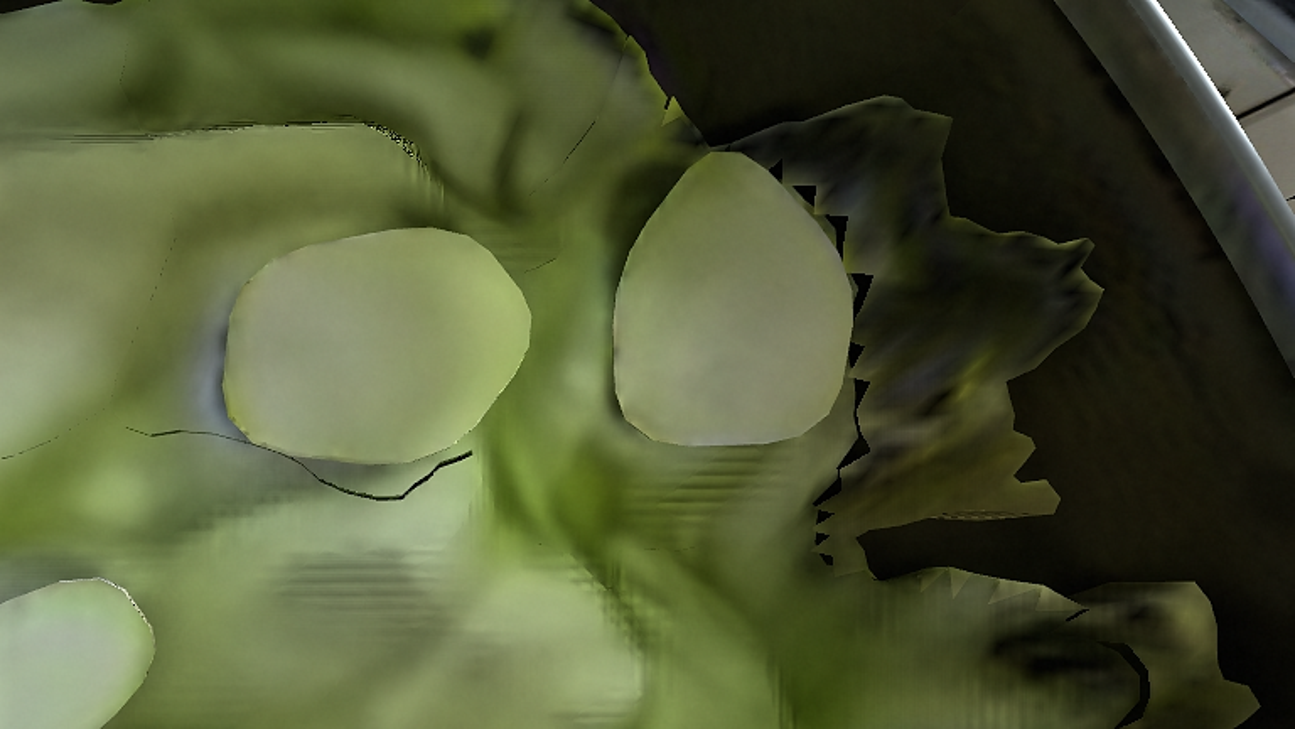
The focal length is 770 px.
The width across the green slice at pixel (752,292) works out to 34 mm.
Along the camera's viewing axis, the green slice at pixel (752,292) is 108 mm out.
